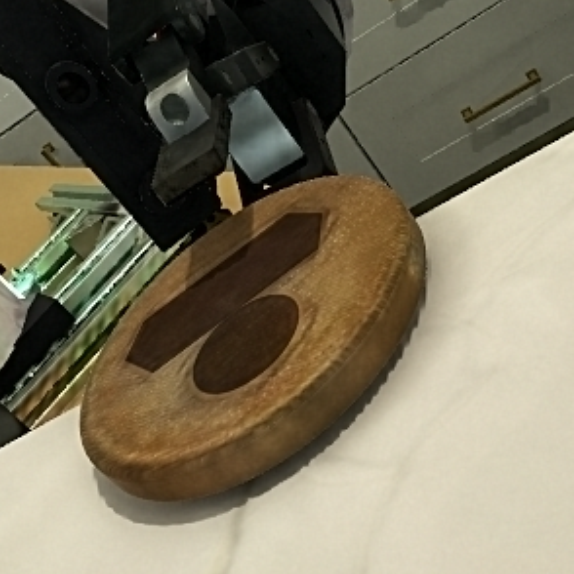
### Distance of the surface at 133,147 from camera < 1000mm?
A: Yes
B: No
A

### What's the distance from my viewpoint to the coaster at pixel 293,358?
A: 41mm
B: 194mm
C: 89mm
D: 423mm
B

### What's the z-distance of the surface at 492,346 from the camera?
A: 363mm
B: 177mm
B

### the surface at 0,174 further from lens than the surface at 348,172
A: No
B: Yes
A

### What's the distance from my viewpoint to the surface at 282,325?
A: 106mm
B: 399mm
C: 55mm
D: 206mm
D

